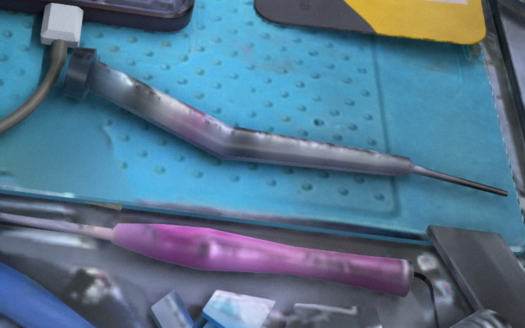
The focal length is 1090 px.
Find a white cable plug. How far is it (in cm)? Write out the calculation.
Pixel: (55, 18)
Endpoints: (42, 22), (81, 28)
Apparent span = √((81 − 42)² + (28 − 22)²) = 39 px
True span ≈ 1.1 cm
Distance from the camera = focal length × true span / apparent span = 1090 × 1.1 / 39 = 30.7 cm
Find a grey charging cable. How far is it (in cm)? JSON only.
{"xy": [58, 48], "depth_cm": 30.9}
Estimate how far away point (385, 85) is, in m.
0.336
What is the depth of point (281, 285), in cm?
28.3
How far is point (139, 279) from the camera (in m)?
0.275
